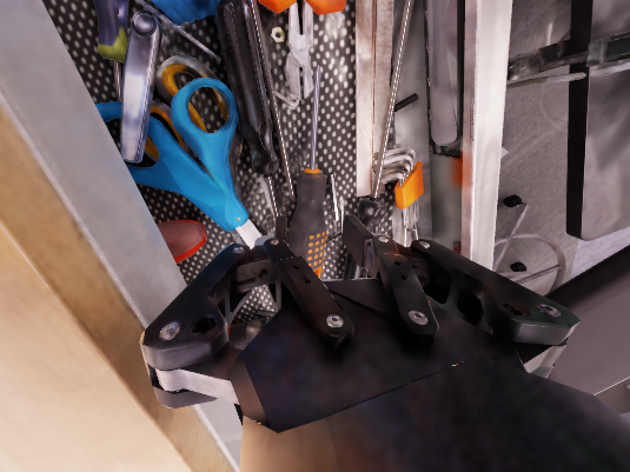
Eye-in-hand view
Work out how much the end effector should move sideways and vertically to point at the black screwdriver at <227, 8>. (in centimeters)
5.3 centimetres to the left, 13.5 centimetres up

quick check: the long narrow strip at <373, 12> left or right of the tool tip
right

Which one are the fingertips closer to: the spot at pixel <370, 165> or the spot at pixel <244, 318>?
the spot at pixel <370, 165>

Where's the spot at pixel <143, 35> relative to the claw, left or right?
left

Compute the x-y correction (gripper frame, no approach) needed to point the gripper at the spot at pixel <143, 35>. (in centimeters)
10.8 centimetres to the left, 12.4 centimetres up

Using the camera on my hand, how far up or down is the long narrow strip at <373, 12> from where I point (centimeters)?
14.1 centimetres up

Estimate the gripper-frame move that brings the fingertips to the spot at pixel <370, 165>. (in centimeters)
5.0 centimetres to the right, 4.2 centimetres up, 2.6 centimetres forward

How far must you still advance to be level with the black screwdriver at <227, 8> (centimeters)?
0.8 centimetres

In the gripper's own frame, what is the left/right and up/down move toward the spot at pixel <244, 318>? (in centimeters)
6.2 centimetres to the left, 11.5 centimetres down

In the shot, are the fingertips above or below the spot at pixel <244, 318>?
above

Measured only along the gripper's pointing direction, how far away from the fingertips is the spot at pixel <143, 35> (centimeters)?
1.8 centimetres

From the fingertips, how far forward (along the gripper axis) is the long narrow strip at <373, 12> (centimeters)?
2.1 centimetres

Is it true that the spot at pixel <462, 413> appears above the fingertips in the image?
no

